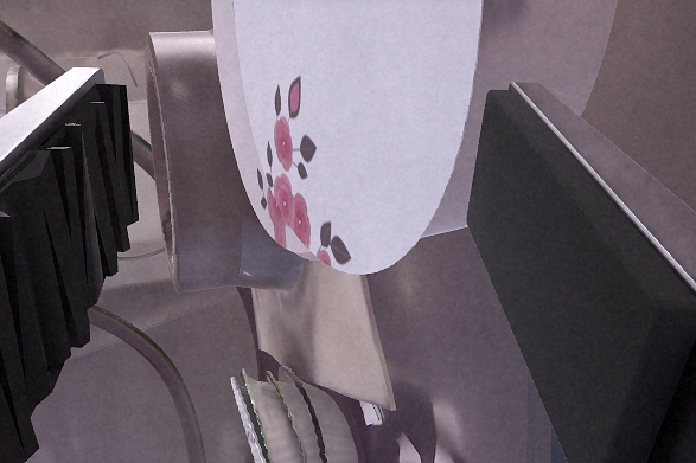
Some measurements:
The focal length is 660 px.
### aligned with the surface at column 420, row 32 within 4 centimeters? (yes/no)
Yes.

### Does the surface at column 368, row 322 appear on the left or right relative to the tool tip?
Going by the photo, right.

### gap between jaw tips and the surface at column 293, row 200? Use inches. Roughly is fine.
Roughly 7 inches.

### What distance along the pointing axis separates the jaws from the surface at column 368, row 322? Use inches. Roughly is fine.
8 inches forward.

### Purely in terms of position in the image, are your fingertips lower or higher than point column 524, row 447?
In the image, the fingertips appear higher than point column 524, row 447.

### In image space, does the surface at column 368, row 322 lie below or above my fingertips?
The surface at column 368, row 322 appears below the fingertips in the picture.

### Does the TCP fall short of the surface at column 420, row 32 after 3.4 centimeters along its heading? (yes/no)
Yes.

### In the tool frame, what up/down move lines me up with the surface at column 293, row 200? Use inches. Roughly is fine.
Move 3 inches down.

